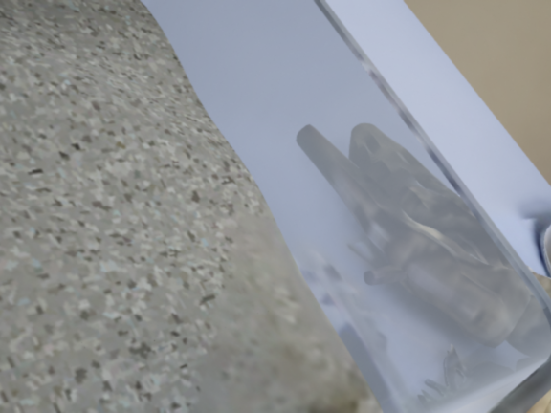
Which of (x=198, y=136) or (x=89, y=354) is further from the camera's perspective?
(x=198, y=136)

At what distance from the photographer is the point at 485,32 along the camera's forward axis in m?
0.469

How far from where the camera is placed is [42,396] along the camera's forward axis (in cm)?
12.2

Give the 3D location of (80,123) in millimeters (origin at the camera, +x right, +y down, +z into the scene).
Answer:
(-50, -21, 169)

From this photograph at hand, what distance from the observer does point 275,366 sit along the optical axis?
154 millimetres

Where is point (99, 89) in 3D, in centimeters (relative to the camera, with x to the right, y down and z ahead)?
(-4.8, -3.2, 18.1)

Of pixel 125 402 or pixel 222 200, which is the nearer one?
pixel 125 402

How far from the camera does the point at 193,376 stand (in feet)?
0.465

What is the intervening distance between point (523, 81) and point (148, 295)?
0.378 metres

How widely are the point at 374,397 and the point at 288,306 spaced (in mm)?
31

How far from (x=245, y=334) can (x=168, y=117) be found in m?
0.070

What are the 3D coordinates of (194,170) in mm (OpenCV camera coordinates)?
(-22, -10, 179)

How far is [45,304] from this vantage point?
0.438 ft

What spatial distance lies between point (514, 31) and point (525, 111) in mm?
58

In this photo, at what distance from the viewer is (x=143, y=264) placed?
152mm

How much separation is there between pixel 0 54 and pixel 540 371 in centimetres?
14.7

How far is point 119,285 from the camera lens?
145mm

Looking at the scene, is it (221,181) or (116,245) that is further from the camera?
(221,181)

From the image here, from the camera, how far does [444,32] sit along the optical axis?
19.34 inches

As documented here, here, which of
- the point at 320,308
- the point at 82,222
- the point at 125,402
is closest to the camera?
the point at 125,402

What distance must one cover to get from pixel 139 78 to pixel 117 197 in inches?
1.98

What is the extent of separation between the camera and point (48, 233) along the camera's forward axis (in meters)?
0.144

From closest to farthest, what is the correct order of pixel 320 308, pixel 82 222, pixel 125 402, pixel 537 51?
pixel 125 402 → pixel 82 222 → pixel 320 308 → pixel 537 51
